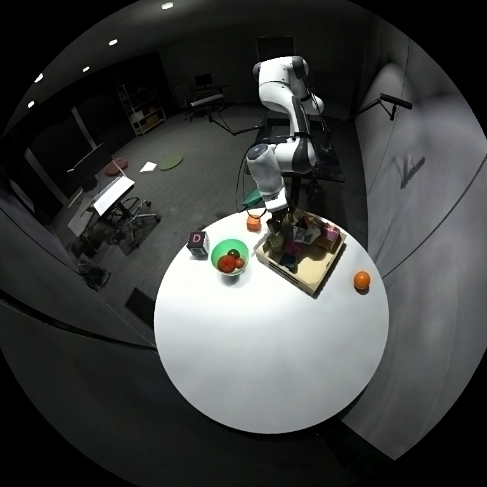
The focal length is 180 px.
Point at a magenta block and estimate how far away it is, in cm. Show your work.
Pixel: (292, 248)
Endpoints: (282, 244), (300, 250)
Size in pixels = sqrt((300 - 282)^2 + (250 - 244)^2) = 19 px
Real size ≈ 7.6 cm
Distance from the camera = focal length * real size / size in pixels = 180 * 7.6 / 19 = 72.0 cm
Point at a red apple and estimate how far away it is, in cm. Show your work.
Pixel: (224, 263)
Endpoints: (217, 264), (236, 264)
Size in pixels = 236 - 217 = 19 px
Real size ≈ 7.1 cm
Distance from the camera = focal length * real size / size in pixels = 180 * 7.1 / 19 = 67.3 cm
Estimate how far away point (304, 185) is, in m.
2.05
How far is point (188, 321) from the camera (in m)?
0.66
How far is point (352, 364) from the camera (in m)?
0.48
